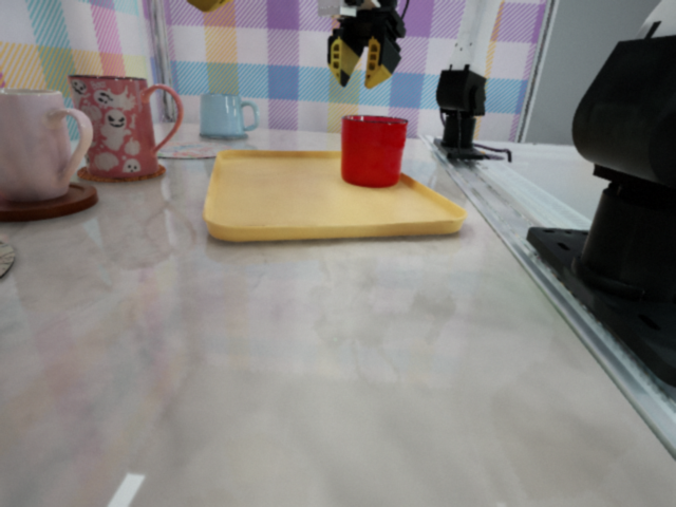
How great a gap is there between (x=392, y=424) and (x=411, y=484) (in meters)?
0.03

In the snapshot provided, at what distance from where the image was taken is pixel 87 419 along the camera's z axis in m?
0.17

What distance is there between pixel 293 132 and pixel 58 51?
0.51 meters

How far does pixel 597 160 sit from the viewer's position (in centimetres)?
25.1

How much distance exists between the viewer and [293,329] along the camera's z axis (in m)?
0.23

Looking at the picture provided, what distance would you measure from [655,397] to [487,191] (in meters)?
0.40

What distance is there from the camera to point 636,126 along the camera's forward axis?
0.21 metres

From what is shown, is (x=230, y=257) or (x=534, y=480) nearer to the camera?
(x=534, y=480)

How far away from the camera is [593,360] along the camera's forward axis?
22.2 centimetres

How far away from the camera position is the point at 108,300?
0.824 ft

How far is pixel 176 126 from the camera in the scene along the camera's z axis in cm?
50.9

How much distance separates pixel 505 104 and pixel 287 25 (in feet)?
2.08

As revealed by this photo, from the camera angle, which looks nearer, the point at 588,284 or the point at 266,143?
the point at 588,284

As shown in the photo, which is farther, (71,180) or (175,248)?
(71,180)

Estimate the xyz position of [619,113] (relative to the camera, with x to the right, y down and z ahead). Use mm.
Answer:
(159, -79, 219)

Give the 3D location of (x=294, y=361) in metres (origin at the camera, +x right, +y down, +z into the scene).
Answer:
(-0.023, 0.058, 0.207)

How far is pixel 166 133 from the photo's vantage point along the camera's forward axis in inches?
35.37
